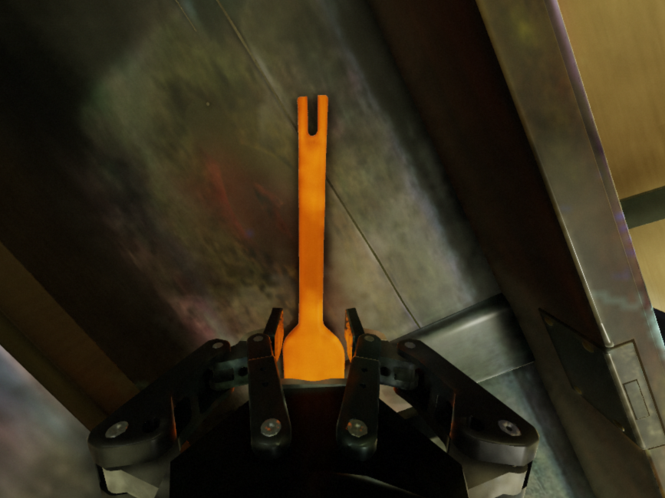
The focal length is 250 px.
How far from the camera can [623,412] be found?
5.50 inches

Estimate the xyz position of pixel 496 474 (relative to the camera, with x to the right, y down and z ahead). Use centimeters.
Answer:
(4.7, 6.6, 7.6)

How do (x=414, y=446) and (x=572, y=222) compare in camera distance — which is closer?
(x=414, y=446)

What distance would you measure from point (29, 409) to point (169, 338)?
0.491ft

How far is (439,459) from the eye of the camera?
0.073 meters

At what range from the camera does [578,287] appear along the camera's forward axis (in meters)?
0.123

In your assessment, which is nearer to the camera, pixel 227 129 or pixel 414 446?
pixel 414 446

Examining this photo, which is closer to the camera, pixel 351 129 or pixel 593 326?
pixel 593 326

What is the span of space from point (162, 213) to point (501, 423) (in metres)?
0.240

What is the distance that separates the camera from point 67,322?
119mm

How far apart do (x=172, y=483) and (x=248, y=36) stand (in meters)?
0.229

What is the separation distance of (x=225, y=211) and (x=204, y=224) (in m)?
0.021

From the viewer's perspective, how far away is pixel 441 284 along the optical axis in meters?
0.212

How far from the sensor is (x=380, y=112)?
0.180m

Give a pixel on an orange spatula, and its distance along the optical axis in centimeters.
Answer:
[303,355], 21.8 centimeters

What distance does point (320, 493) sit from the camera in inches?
1.50

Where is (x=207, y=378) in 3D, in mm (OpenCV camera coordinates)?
(-63, 64, 119)

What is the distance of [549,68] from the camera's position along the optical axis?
0.099 m
